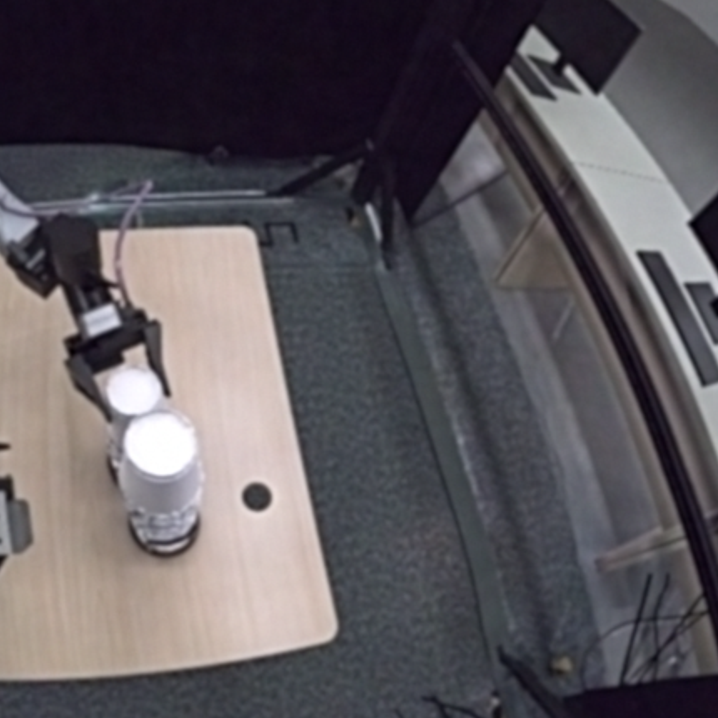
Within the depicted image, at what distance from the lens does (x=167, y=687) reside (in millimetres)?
1175

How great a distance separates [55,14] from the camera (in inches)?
52.47

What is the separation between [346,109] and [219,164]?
1.939ft

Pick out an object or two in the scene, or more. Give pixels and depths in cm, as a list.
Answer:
- white paper cup (172, 451): 41.6 cm

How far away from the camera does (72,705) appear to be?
1054 millimetres

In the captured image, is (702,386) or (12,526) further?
(702,386)

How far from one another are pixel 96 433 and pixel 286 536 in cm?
34.5

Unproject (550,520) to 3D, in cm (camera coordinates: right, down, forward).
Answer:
(71.2, 59.6, 181.2)

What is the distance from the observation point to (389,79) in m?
1.97

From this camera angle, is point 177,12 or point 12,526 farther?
point 177,12

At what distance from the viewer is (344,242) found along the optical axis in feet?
6.87

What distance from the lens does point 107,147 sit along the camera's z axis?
6.353ft

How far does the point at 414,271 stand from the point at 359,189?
41.0 centimetres

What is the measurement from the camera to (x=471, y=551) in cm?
163.5

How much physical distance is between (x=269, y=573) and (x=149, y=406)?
0.37m

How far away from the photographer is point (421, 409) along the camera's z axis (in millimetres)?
1830

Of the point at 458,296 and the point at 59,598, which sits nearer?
the point at 59,598

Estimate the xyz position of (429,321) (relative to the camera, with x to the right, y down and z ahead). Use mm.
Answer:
(278, -145, 2047)
